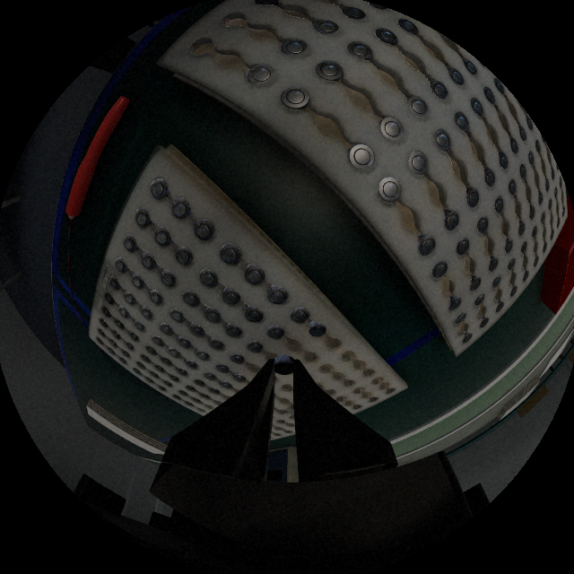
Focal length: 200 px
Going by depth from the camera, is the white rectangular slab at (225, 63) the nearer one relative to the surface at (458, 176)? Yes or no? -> Yes.
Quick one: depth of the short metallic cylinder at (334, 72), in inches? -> 2.0 in.
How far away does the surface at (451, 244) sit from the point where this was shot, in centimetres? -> 9.0 cm.
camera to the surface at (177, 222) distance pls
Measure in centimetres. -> 10.2 cm.
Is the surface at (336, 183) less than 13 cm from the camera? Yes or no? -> Yes.
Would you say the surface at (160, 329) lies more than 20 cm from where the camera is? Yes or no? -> No.
